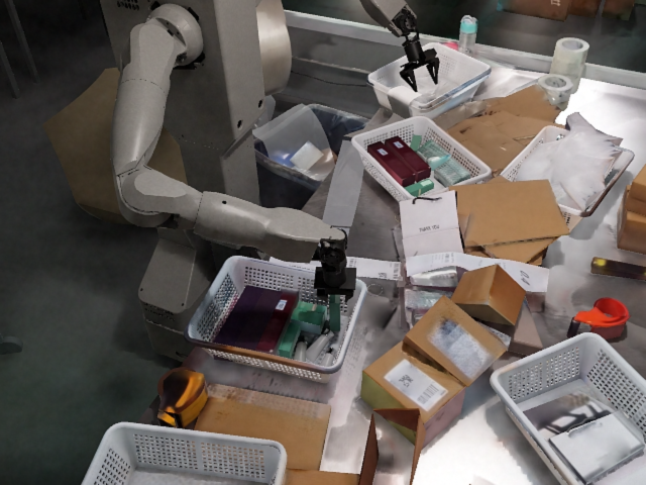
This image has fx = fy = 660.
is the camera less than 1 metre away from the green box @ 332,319 No
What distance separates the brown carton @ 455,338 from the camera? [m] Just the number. 1.53
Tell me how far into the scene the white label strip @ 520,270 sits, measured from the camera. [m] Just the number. 1.76
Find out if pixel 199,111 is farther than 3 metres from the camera No
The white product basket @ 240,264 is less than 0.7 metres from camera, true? No
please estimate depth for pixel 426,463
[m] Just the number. 1.48
